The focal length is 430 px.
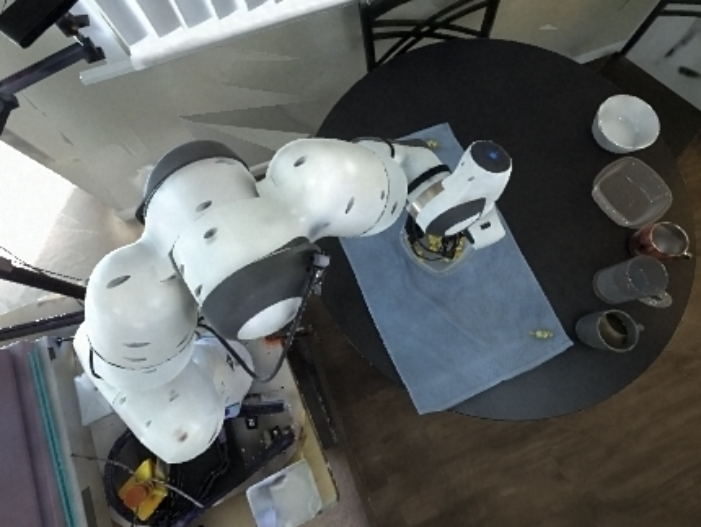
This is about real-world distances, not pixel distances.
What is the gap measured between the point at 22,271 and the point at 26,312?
379 millimetres

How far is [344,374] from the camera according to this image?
178.2 centimetres

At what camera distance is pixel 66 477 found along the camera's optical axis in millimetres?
905

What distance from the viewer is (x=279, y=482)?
2.866 ft

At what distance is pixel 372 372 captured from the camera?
1781 mm

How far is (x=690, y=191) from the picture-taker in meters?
1.892

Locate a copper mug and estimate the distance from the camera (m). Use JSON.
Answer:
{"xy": [667, 245], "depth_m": 1.063}

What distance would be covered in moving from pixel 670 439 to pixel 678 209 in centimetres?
106.4

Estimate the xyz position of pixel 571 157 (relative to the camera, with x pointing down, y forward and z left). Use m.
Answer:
(-0.294, 1.148, -0.608)

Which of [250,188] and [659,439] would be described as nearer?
[250,188]

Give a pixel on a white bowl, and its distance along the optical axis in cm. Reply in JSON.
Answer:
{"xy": [618, 111], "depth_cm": 114.6}

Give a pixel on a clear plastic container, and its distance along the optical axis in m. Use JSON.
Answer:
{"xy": [623, 181], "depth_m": 1.128}

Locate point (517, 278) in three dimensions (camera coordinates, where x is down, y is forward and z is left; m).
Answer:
(0.031, 1.083, -0.419)

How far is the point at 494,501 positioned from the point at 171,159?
1737 millimetres

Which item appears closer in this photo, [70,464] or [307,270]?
[307,270]

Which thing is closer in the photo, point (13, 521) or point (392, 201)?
point (392, 201)

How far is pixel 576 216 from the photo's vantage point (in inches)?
43.85

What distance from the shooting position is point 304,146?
419 millimetres

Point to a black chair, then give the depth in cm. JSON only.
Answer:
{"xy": [690, 124], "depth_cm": 151.5}

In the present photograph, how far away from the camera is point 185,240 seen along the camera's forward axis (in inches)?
15.75

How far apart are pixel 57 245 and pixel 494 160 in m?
1.942
